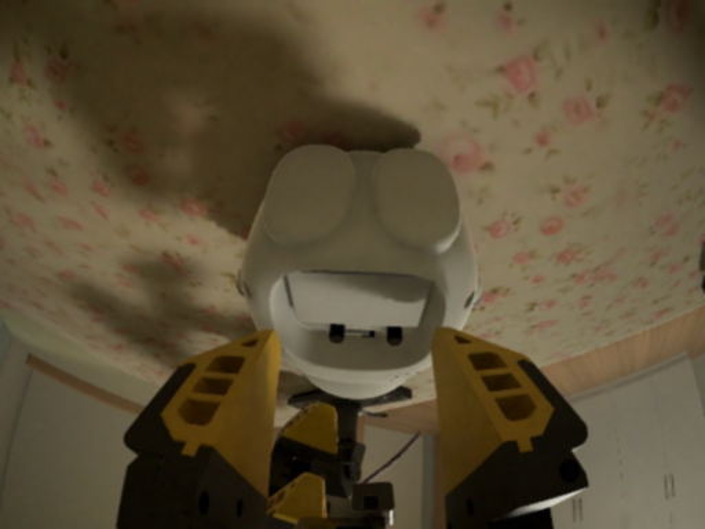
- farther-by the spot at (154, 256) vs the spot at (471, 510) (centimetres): 16.7
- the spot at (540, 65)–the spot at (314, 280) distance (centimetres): 13.8
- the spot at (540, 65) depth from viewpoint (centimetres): 11.4
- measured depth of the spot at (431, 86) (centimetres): 13.2
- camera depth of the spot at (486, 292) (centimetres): 26.6
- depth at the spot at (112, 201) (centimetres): 19.3
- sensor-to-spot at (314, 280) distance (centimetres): 12.8
